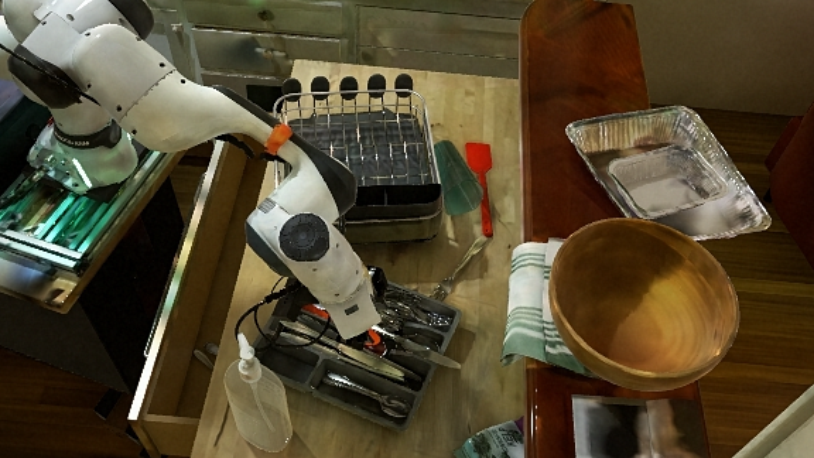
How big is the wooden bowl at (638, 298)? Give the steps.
Actual size ≈ 27.7 cm
Edges: (554, 261), (729, 349)
Size in pixels = sqrt((729 - 554)^2 + (349 - 261)^2) = 196 px
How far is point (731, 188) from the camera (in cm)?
136.8
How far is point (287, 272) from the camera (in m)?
1.06
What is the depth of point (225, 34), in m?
2.27
